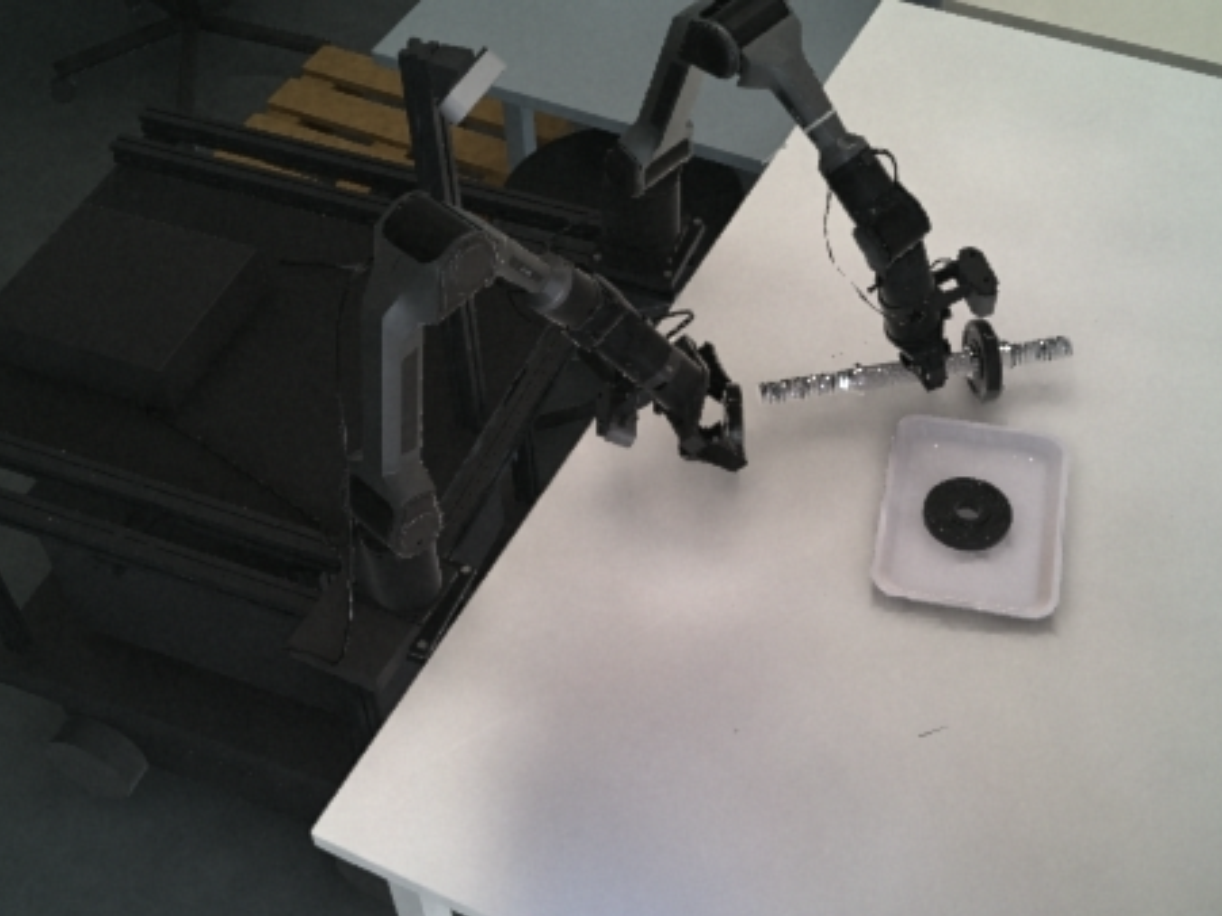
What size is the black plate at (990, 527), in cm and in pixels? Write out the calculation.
True span ≈ 9.3 cm
Edges: (924, 503), (1010, 525)
Apparent span = √((1010 - 924)² + (525 - 503)²) = 89 px
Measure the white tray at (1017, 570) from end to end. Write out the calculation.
True span ≈ 19.4 cm
Edges: (880, 503), (1064, 529)
Apparent span = √((1064 - 880)² + (529 - 503)²) = 186 px
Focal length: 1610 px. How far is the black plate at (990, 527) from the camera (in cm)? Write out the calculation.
Depth = focal length · true span / apparent span = 1610 · 9.3 / 89 = 168.2 cm
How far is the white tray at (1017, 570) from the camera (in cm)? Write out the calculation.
Depth = focal length · true span / apparent span = 1610 · 19.4 / 186 = 167.9 cm
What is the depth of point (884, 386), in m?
1.823
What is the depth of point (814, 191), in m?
2.107
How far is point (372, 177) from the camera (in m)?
2.173
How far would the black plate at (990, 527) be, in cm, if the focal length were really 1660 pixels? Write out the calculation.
Depth = focal length · true span / apparent span = 1660 · 9.3 / 89 = 173.5 cm
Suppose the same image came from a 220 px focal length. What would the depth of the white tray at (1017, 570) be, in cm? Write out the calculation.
Depth = focal length · true span / apparent span = 220 · 19.4 / 186 = 22.9 cm
